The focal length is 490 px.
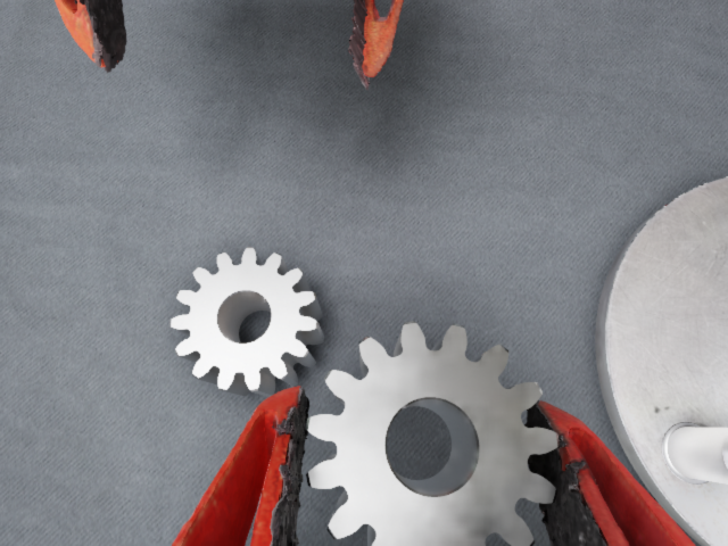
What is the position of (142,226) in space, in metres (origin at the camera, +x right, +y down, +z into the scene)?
(-0.079, -0.017, 0.177)

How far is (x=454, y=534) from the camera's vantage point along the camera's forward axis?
78 millimetres

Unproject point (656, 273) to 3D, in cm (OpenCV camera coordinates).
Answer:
(9.8, 0.0, 16.4)

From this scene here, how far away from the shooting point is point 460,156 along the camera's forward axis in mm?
186

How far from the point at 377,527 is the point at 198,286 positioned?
0.12 m

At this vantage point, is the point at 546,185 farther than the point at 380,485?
Yes

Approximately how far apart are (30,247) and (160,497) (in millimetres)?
99

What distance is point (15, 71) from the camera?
7.72 inches

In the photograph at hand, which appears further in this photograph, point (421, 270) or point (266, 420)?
point (421, 270)

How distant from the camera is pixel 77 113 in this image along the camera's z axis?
0.625 ft

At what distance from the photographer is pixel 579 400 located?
0.16 meters

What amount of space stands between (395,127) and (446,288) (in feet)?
0.22

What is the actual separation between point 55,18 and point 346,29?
120 mm

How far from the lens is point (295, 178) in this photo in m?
0.18

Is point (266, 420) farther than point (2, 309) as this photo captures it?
No

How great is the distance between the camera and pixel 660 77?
0.20 metres

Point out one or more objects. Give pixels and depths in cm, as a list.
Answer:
- silver gear (472, 514): 7.8 cm

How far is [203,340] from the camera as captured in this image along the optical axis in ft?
0.46
